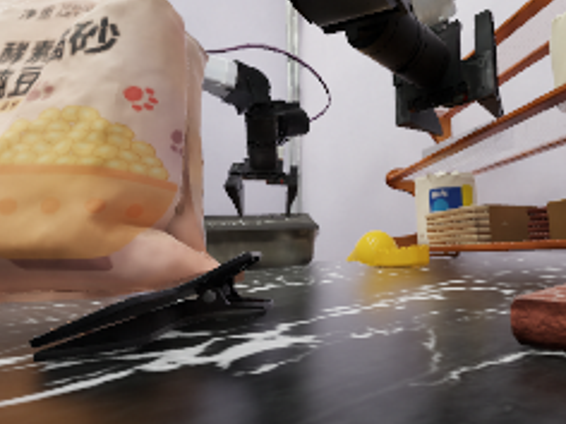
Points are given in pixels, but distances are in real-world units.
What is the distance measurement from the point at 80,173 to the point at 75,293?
84mm

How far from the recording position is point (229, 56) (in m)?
1.161

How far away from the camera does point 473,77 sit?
0.352m

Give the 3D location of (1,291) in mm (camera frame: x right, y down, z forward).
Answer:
(-162, 53, 329)

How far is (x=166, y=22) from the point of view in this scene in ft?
1.042

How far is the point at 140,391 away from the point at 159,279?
8.57 inches

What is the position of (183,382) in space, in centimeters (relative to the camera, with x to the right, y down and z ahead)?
(-1.3, 3.0, 7.5)

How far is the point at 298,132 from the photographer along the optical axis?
793mm

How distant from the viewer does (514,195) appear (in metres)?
0.588

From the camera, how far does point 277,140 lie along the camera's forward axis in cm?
78.1

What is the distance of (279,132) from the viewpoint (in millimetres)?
793

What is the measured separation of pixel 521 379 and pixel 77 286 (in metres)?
0.303

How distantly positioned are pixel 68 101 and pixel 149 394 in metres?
0.267

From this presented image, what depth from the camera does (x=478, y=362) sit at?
57mm
